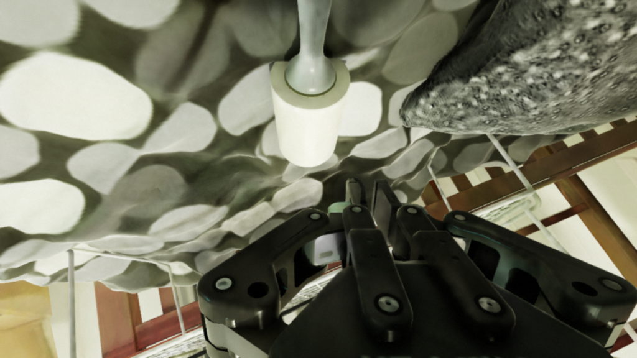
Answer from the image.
So which is further, the surface at column 226, row 275 or the surface at column 376, row 55? -> the surface at column 376, row 55
how far apart the white lint roller at column 322, row 91 and the surface at column 72, row 278 -> 39.4 cm
does the camera sit more than 30 cm from the white lint roller at column 322, row 91
(yes/no) -> no
Find the distance between the surface at column 194, row 263 and the camera. -> 54.3 cm
If I'm looking through this camera, how far away is the surface at column 72, row 278? -> 36.4 cm
What depth does the camera see the surface at column 90, row 130 at? -> 21.7 cm
Please estimate how far the surface at column 552, row 337 lies from the surface at column 376, row 55. -> 23.0 cm
